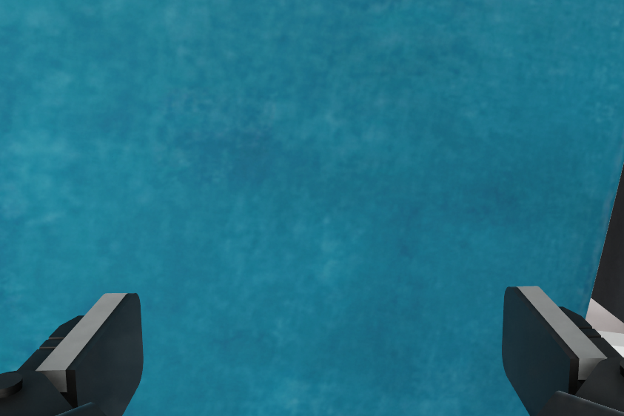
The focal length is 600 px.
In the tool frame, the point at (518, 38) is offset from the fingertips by 14 cm right, 8 cm up and 29 cm forward.
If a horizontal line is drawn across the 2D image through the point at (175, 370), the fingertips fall above it.
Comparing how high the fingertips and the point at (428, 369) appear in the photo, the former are higher.
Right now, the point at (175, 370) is 33 cm from the gripper tips.
